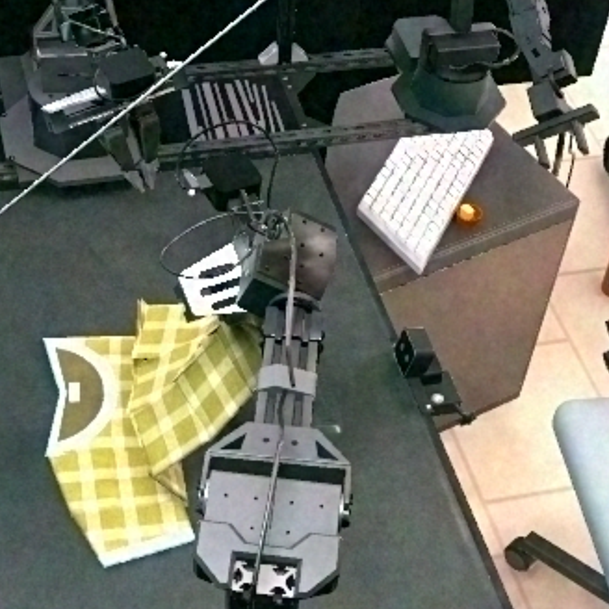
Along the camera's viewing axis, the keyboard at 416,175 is 227 cm out.
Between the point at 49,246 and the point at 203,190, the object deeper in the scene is the point at 49,246.
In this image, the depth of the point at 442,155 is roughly 232 cm.
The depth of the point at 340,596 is 142 cm.
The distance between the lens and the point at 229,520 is 91 cm.
